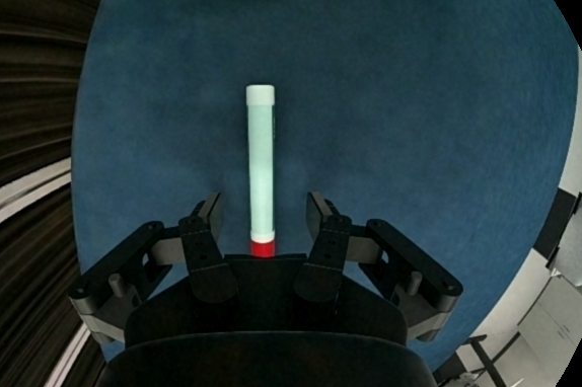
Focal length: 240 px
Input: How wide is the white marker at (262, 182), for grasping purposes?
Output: 0.6in.
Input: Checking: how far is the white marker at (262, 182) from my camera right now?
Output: 6.0in.
